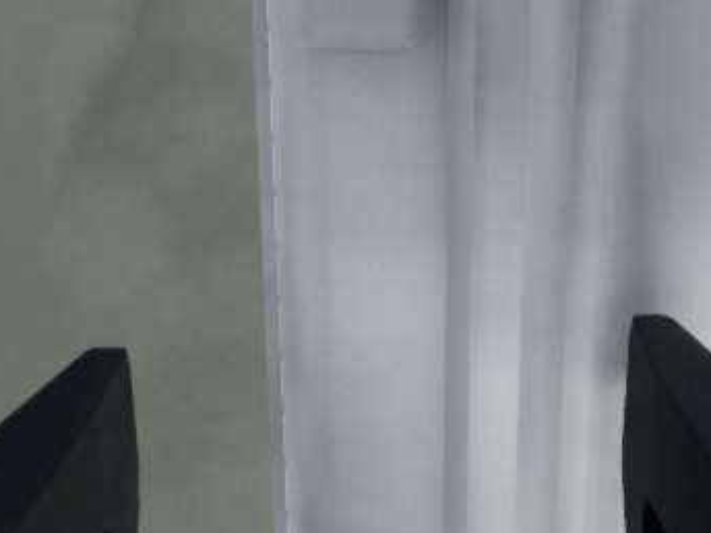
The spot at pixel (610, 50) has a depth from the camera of 6 inches.
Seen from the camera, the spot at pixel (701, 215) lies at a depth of 7 inches.
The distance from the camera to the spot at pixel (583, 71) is 6 inches.
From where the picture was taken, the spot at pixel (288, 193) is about 6 inches away.
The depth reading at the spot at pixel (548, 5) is 6 inches.
